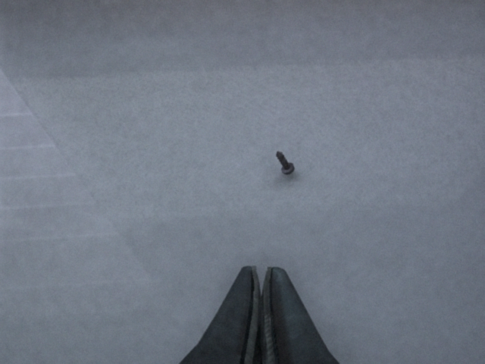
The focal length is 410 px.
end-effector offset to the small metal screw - right: 0.9 centimeters, up: 0.9 centimeters, forward: 4.6 centimeters
